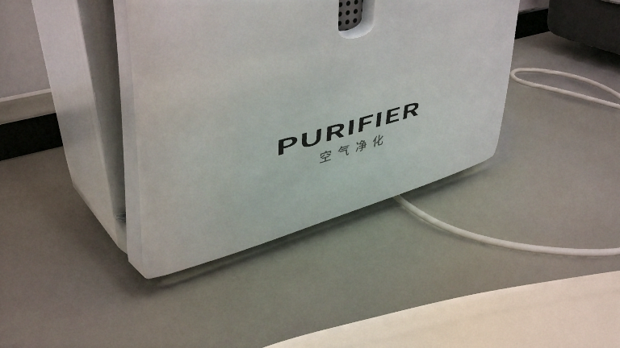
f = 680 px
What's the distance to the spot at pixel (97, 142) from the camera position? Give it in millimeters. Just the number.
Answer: 498
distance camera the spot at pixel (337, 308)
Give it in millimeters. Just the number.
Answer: 501
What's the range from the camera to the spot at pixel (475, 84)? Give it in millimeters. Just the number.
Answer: 608
